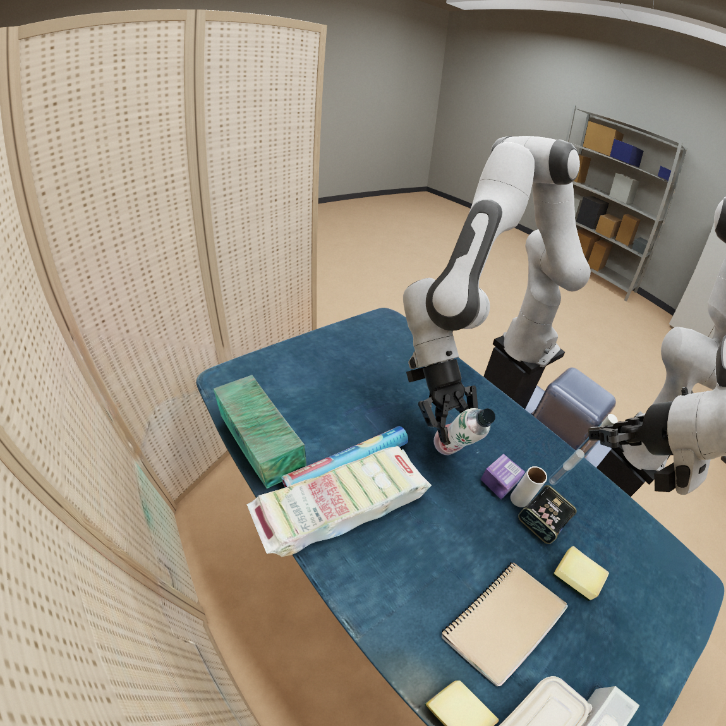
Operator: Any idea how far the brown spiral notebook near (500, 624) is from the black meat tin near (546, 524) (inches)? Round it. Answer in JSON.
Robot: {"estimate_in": 9}
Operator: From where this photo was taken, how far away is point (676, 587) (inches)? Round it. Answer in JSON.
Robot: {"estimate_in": 21}
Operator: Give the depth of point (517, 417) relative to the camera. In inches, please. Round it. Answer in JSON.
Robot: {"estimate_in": 37}
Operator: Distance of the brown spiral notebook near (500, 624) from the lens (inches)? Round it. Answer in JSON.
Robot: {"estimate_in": 21}
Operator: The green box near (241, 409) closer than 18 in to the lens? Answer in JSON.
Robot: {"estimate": false}
